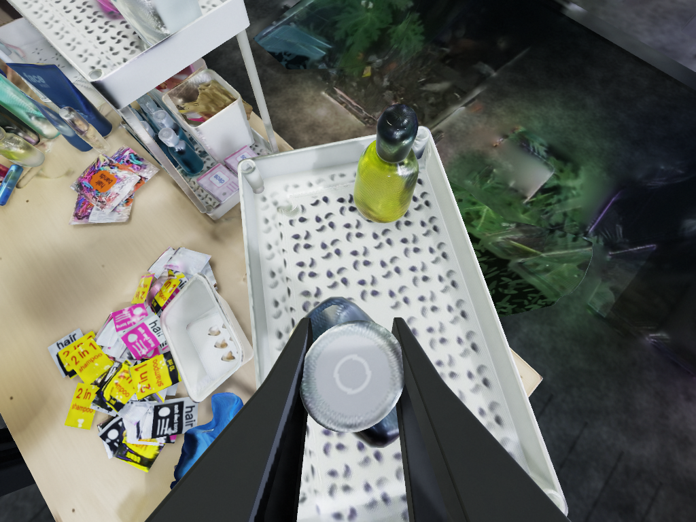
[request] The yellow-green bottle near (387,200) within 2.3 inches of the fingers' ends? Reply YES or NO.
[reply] NO.
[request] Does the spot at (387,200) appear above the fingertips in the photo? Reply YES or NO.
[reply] YES.
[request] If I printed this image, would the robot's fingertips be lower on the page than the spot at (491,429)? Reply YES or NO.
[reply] NO.
